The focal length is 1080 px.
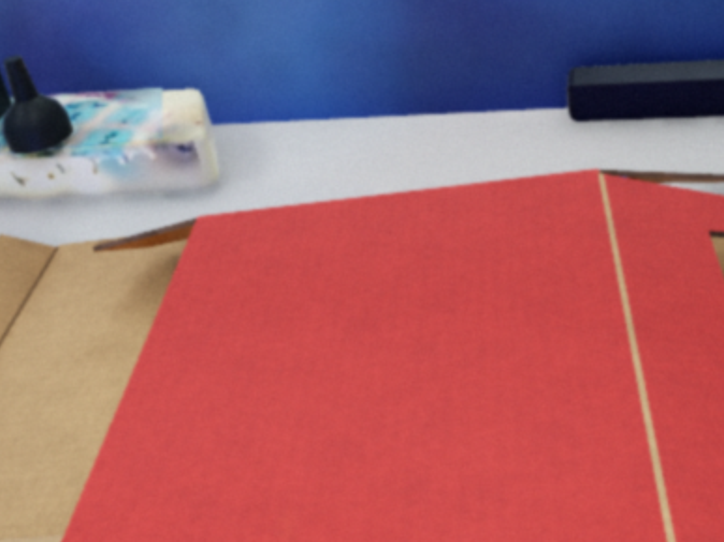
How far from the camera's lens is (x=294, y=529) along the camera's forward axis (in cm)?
29.0

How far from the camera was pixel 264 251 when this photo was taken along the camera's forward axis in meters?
0.414

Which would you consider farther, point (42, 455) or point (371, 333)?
point (42, 455)

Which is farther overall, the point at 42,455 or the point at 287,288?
the point at 42,455

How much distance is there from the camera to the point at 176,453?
1.068 feet

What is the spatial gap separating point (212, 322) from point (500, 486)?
5.26 inches

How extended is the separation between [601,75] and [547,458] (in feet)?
1.134

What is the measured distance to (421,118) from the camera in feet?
2.104

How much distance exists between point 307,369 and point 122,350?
0.561ft

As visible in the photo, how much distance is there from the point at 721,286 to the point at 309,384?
0.138 meters

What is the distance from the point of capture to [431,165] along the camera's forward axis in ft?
1.937

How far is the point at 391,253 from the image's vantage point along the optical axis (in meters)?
0.396

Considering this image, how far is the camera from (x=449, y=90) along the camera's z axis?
646 mm

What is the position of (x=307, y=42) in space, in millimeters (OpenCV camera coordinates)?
(-33, -139, 653)

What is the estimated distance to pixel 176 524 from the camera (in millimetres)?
300

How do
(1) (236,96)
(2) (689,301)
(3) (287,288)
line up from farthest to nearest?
(1) (236,96) > (3) (287,288) > (2) (689,301)

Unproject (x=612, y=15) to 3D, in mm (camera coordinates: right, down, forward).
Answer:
(137, -140, 590)
